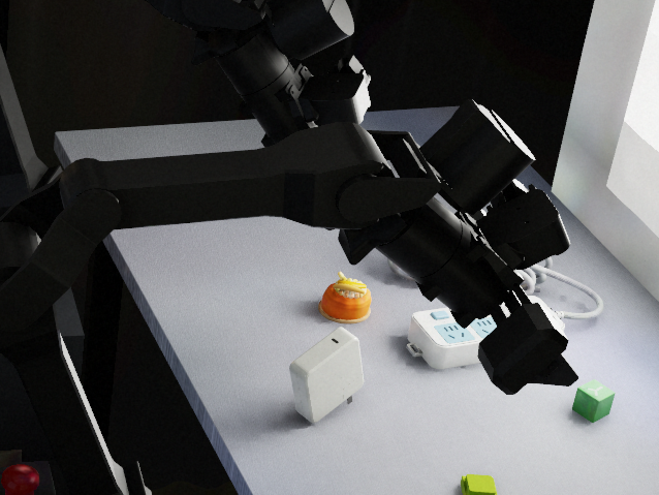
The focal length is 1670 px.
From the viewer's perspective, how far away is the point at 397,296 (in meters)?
1.890

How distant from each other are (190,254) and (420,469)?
1.399ft

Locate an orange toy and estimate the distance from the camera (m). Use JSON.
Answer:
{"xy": [338, 302], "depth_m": 1.813}

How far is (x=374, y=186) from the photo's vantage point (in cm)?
116.3

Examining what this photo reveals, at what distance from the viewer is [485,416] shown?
1.714m

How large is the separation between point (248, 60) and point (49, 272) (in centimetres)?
48.4

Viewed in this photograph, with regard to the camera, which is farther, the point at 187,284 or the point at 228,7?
the point at 187,284

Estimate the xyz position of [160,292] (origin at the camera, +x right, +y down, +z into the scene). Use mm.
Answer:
(-185, 50, 1824)

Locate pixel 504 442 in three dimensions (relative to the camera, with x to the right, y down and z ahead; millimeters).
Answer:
(177, 197, 1681)

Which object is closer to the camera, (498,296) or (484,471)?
(498,296)

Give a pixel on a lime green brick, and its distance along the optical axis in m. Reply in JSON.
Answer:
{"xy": [478, 487], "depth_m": 1.589}

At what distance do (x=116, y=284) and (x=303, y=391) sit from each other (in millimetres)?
603

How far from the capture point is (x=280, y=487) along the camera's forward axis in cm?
156.9

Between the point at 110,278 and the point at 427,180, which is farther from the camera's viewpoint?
the point at 110,278

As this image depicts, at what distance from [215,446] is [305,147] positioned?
1.765 ft

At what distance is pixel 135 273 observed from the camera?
185.0 centimetres

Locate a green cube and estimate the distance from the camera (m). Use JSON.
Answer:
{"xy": [600, 396], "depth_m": 1.726}

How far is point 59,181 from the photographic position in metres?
1.162

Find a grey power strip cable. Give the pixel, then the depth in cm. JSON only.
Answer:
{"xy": [588, 292], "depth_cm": 191.7}

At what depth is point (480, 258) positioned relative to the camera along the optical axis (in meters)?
1.243

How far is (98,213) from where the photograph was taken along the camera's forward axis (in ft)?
3.717

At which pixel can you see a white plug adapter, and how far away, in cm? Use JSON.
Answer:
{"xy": [323, 371], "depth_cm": 162.6}
